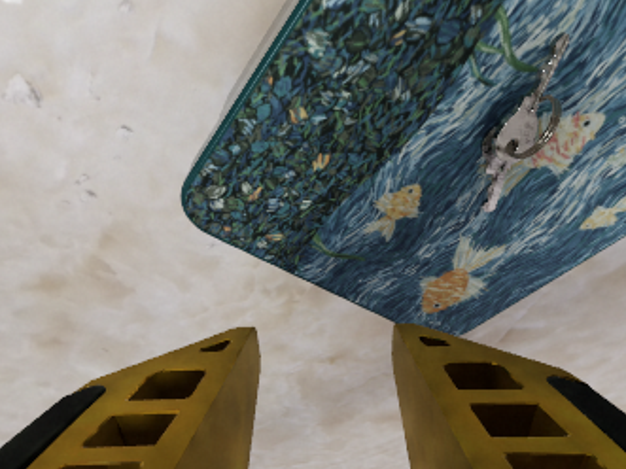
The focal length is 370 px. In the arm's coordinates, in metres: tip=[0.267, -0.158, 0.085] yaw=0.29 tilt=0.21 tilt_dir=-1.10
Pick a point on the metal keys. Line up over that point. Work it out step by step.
Metal keys: at (496, 144)
Going straight down, the gripper lands at: (316, 247)
Error right in the picture: about 0.045 m
Error up in the picture: about 0.040 m
Picture right, in the arm's axes = (cos(yaw), sin(yaw)) = (cos(0.29), sin(0.29)) = (0.958, 0.286)
Picture up, in the arm's axes = (-sin(yaw), cos(yaw)) = (-0.286, 0.958)
Move = error right * picture right + error up * picture up = 0.045 * (0.958, 0.286) + 0.040 * (-0.286, 0.958) = (0.032, 0.051) m
Target = tip + move = (0.267, -0.158) + (0.032, 0.051) = (0.299, -0.107) m
Length of the move = sqrt(0.032^2 + 0.051^2) = 0.060 m
Lined up to begin with (within 0.02 m)? 0.060 >= 0.02, so no
